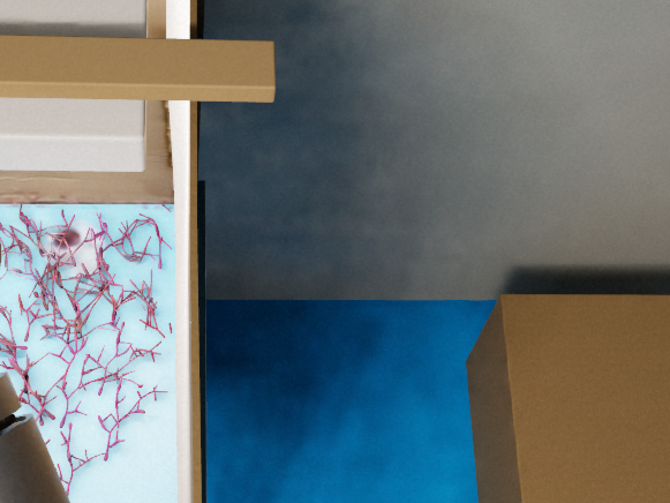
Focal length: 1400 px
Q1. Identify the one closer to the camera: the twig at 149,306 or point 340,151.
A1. twig at 149,306

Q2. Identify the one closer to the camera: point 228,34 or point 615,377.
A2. point 228,34

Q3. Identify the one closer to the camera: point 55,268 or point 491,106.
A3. point 55,268

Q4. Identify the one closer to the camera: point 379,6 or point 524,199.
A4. point 379,6

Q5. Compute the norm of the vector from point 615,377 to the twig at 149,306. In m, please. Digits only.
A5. 0.87

